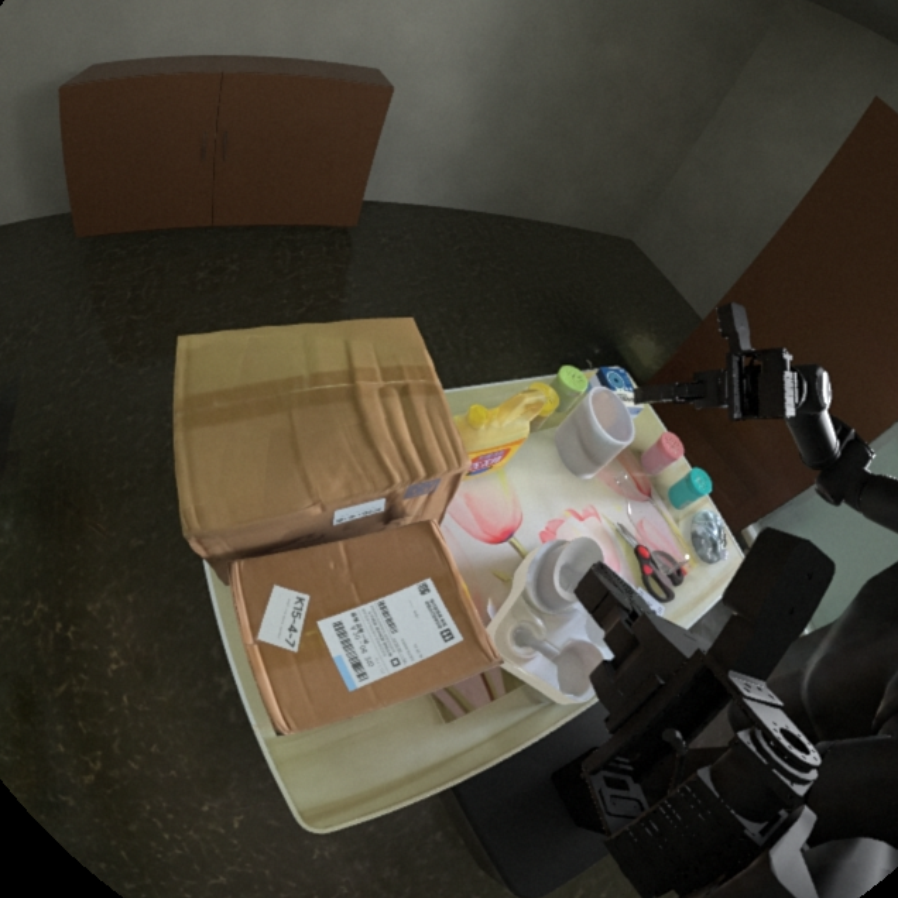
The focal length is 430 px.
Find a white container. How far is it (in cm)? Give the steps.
Position in the image: (609, 421)
Edge pixels: (563, 463), (623, 403)
Span in the image = sqrt((623 - 563)**2 + (463 - 403)**2) = 85 px
True span ~ 15.9 cm
Depth = focal length * true span / span in the image = 430 * 15.9 / 85 = 80.4 cm
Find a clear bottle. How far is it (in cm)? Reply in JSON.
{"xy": [665, 540], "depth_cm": 68.6}
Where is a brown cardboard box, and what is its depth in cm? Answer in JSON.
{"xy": [318, 607], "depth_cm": 35.6}
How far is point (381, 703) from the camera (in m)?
0.318
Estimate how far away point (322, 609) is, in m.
0.356
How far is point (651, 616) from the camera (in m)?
0.218
